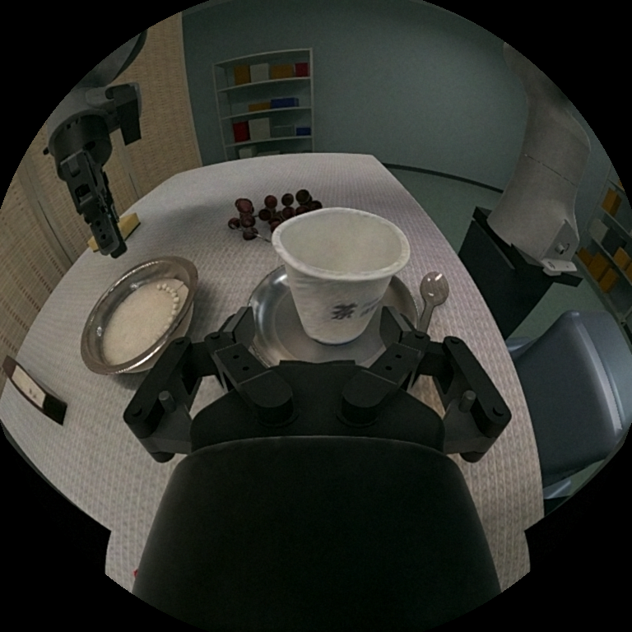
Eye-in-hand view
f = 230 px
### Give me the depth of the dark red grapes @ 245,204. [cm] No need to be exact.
26 cm

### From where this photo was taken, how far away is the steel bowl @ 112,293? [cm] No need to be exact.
17 cm

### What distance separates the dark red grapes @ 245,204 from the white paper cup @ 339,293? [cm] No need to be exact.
22 cm

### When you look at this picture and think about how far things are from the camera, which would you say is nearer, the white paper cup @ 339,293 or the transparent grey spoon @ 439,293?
the white paper cup

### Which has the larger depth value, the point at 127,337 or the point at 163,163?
the point at 163,163

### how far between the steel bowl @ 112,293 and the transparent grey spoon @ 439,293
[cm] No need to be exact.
34 cm

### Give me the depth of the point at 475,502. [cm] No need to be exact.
9 cm

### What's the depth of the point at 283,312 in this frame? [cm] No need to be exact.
19 cm

